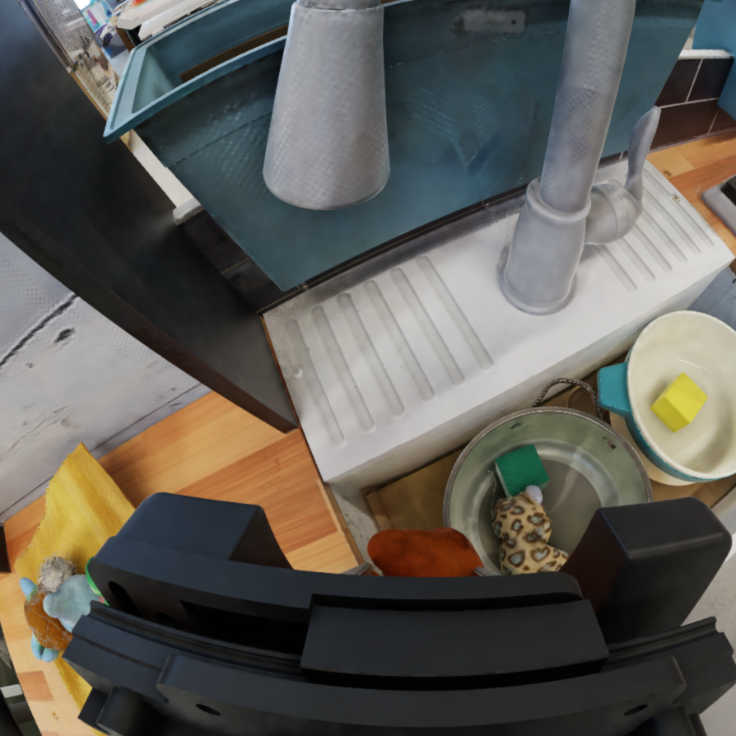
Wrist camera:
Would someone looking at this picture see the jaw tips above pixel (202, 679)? Yes.
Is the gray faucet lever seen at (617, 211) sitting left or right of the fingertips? Right.
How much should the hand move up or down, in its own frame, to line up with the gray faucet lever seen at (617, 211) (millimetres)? Up: 139 mm.
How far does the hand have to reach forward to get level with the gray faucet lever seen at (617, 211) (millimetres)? 88 mm.
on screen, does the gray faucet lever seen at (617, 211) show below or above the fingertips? Above.
